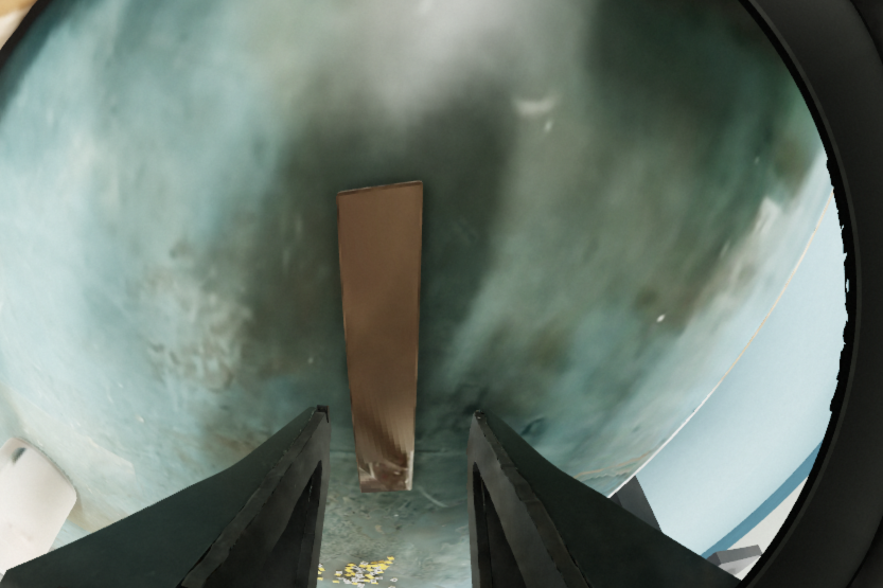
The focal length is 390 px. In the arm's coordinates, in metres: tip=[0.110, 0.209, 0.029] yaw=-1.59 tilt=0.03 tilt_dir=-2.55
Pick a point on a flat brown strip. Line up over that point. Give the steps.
Flat brown strip: at (377, 279)
Where the gripper would land: (399, 406)
Error right in the image ≈ -0.005 m
Error up in the image ≈ 0.038 m
Image right, in the arm's axes = (cos(yaw), sin(yaw)) = (cos(-1.59), sin(-1.59)) = (-0.019, -1.000)
Image up, in the arm's axes = (-sin(yaw), cos(yaw)) = (1.000, -0.019)
Move = error right × image right + error up × image up = -0.005 × (-0.019, -1.000) + 0.038 × (1.000, -0.019) = (0.038, 0.004) m
New position = tip + move = (0.110, 0.209) + (0.038, 0.004) = (0.148, 0.213) m
Distance to move = √(0.038² + 0.004²) = 0.038 m
Lined up before moving (within 0.02 m)? 0.038 ≥ 0.02, so no
